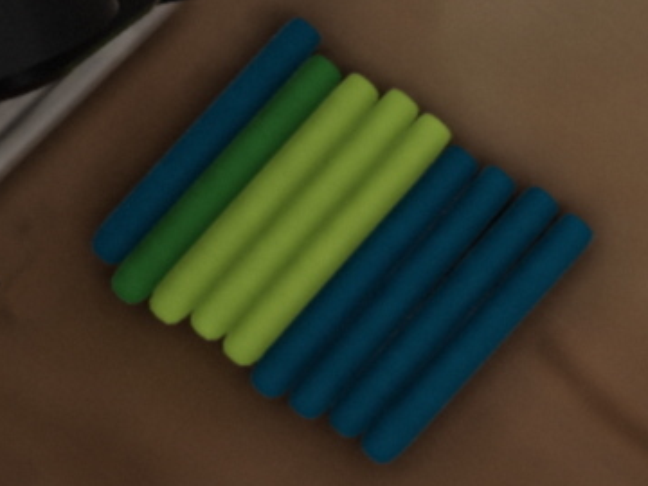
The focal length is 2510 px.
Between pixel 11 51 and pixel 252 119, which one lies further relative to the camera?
pixel 252 119

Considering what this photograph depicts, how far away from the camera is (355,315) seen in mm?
802

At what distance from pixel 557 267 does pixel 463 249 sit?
1.21 inches

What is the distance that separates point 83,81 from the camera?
2.691 feet

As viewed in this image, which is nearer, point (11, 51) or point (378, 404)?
point (11, 51)

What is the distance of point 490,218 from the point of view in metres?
0.81

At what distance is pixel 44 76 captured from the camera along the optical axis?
57.6 centimetres

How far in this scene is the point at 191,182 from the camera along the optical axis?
812 mm

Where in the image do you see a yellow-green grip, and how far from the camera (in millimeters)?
(233, 288), 800 millimeters

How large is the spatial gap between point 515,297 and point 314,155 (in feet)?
0.26

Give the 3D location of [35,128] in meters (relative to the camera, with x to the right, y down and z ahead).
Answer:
(-0.093, -0.037, 0.817)

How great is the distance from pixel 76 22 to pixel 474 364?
0.27 meters

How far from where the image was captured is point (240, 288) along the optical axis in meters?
0.80

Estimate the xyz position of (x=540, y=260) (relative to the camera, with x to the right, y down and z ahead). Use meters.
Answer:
(0.069, 0.006, 0.803)

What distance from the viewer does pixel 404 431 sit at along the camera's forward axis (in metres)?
0.79

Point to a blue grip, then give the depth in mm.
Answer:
[450, 171], 810 mm

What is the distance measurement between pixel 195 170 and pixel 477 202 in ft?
0.30

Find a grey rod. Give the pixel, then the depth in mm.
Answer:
(62, 105), 819 mm

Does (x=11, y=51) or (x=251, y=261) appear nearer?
(x=11, y=51)

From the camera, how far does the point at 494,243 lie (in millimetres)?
804
